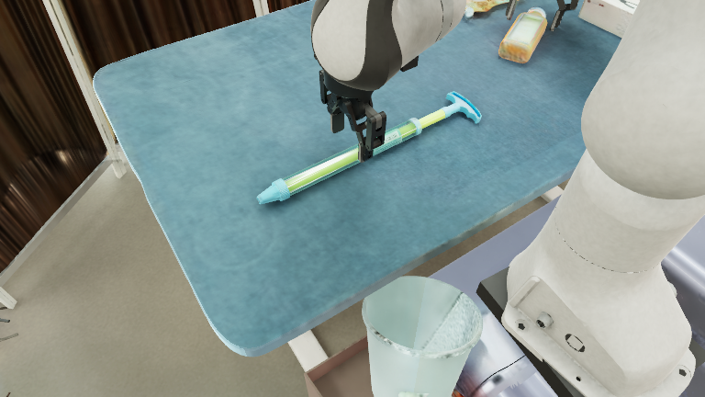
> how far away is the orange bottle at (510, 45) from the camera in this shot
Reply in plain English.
Roughly 37 in.
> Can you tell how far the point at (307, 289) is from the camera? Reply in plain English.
Its depth is about 25 in.
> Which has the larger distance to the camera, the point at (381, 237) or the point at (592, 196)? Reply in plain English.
The point at (381, 237) is more distant.
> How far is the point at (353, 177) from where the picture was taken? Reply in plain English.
Somewhere near 30 in.
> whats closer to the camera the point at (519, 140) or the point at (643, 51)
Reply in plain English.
The point at (643, 51) is closer to the camera.
